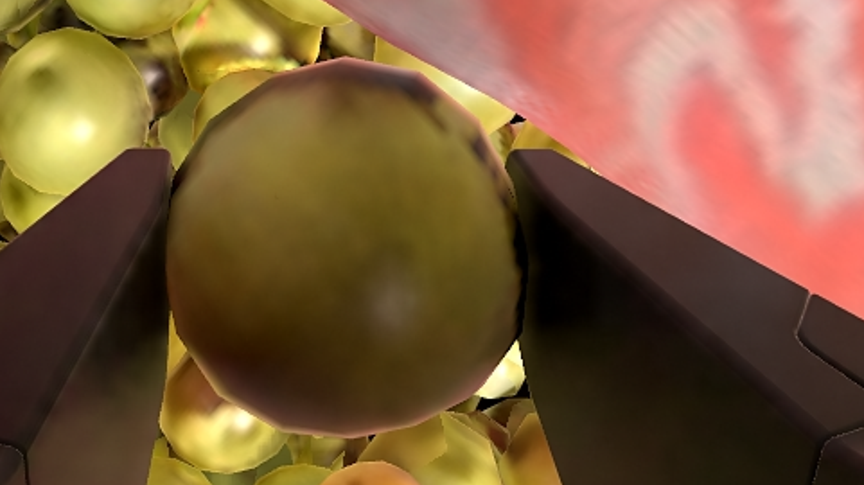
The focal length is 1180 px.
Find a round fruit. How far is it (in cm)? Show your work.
Position in the image: (385, 302)
Endpoints: (303, 66), (382, 432)
Size in the image = sqrt((382 - 303)^2 + (432 - 66)^2) = 374 px
Actual size: about 3.0 cm
Distance = focal length * actual size / size in the image = 1180 * 3.0 / 374 = 9.5 cm
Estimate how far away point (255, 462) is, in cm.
27.6
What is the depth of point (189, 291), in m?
0.095
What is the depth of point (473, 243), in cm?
9.2
